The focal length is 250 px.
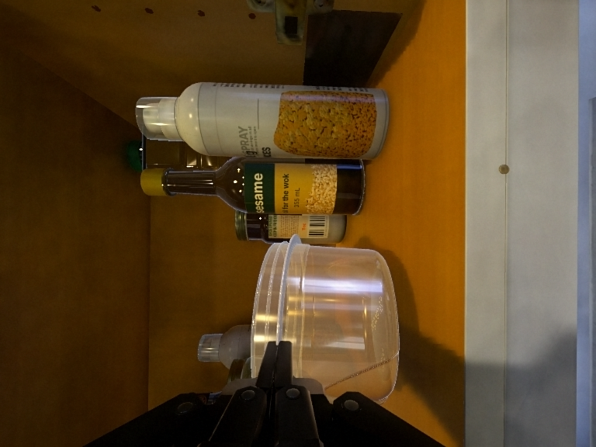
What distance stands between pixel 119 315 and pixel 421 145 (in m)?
0.371

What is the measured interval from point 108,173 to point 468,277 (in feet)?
1.159

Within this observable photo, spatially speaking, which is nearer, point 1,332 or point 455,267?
point 455,267

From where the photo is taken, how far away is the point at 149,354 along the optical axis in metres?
0.371

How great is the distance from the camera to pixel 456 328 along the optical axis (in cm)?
11.1

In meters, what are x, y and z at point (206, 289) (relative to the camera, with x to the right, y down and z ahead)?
(-0.141, 0.102, 0.376)

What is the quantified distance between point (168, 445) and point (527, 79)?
0.186 m

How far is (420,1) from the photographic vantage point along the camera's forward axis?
0.145 meters

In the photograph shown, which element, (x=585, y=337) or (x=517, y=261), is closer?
(x=517, y=261)

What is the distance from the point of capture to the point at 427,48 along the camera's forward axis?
0.136 meters

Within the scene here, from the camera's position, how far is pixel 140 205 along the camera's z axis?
0.349 m

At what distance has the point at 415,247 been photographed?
14.7 cm

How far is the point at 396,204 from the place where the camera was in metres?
0.174

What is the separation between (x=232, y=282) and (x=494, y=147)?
35.2 centimetres

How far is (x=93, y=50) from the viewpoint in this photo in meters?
0.189

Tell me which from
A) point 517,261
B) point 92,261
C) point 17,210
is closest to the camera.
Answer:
point 517,261

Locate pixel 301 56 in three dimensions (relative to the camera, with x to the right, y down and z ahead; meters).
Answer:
(0.003, -0.131, 0.193)

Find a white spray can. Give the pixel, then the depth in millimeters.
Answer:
(205, 128), 183 millimeters
